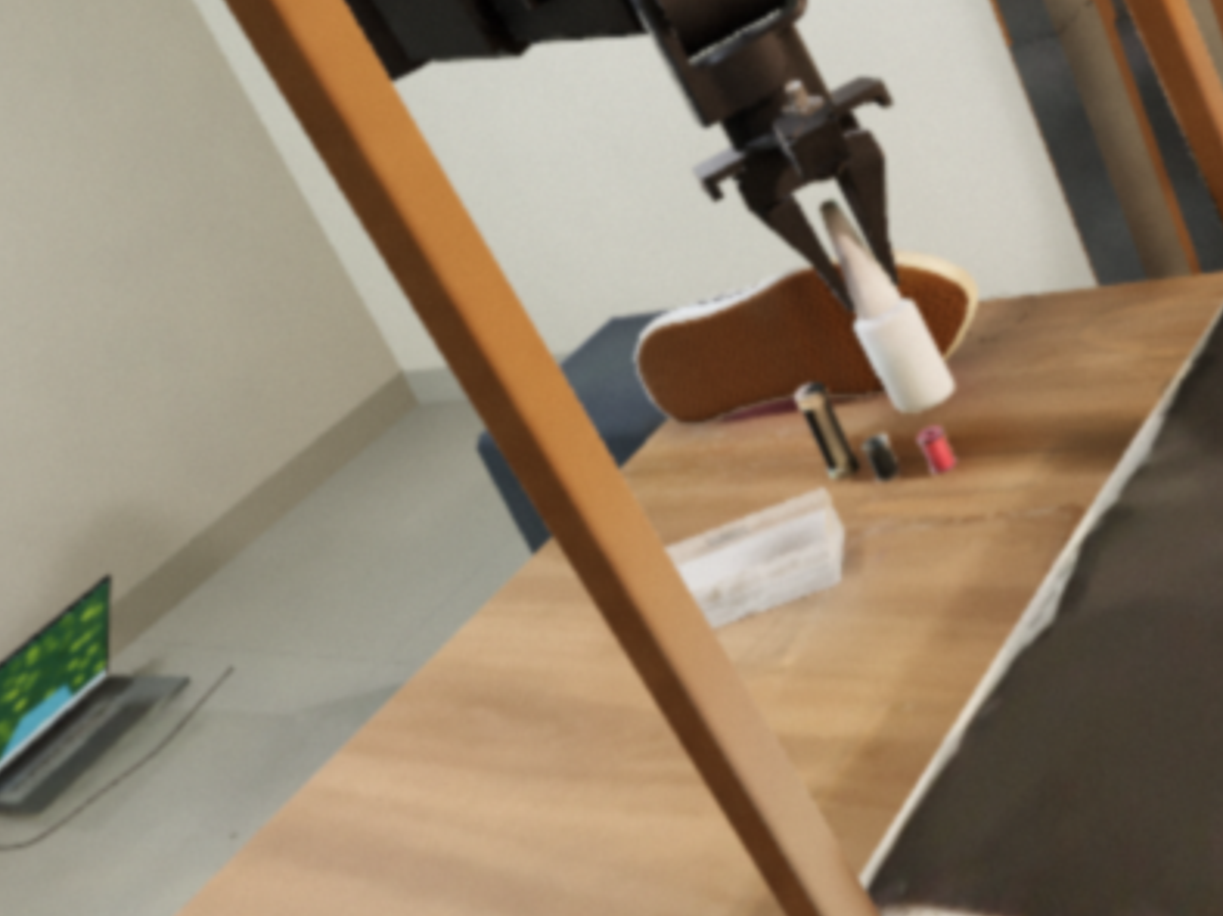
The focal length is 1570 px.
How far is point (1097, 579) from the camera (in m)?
0.634
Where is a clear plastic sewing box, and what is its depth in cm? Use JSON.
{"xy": [796, 551], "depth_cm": 89.9}
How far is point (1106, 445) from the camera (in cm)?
90.8
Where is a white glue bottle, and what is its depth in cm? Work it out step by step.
Location: (895, 346)
Edges: (882, 313), (928, 406)
Size in pixels = √((928 - 882)² + (406 - 313)²) = 104 px
Real size ≈ 5.5 cm
Distance from the camera = focal length × real size / size in pixels = 1570 × 5.5 / 104 = 83.0 cm
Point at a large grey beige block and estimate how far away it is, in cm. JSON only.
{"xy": [1171, 805], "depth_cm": 50.8}
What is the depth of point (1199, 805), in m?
0.503
